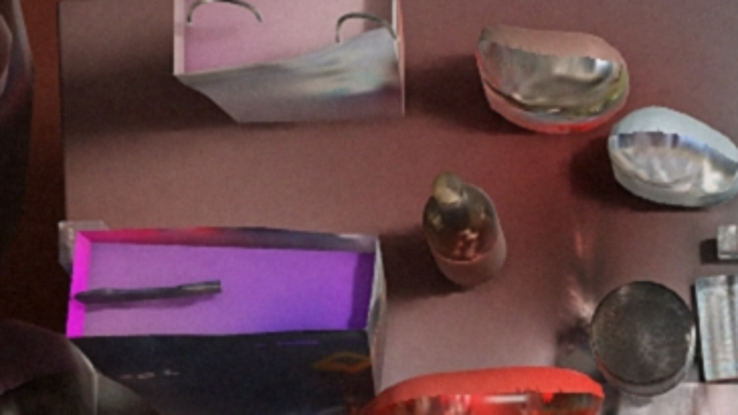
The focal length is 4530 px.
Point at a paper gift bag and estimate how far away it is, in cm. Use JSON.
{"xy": [280, 29], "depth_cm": 442.4}
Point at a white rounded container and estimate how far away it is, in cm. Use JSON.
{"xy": [702, 158], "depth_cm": 455.5}
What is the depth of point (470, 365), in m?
4.61
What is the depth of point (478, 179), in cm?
465.8
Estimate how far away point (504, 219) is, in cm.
464.6
